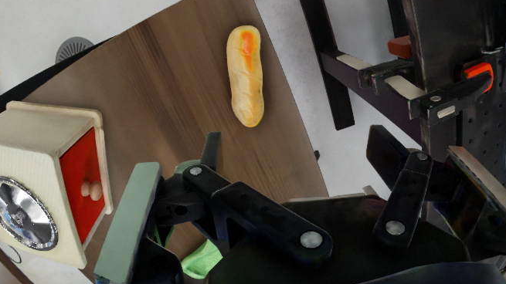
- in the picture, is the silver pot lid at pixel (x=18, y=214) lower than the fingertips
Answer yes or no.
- Yes
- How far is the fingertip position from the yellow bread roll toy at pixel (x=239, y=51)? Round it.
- 12 cm
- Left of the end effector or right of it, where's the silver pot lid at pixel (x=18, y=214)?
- Left
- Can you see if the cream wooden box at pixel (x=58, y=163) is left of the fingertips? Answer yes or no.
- Yes
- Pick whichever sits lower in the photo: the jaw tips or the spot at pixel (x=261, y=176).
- The spot at pixel (x=261, y=176)
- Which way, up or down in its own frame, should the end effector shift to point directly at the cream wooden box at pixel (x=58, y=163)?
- Down
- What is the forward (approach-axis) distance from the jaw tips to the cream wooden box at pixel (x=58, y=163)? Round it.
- 3 cm
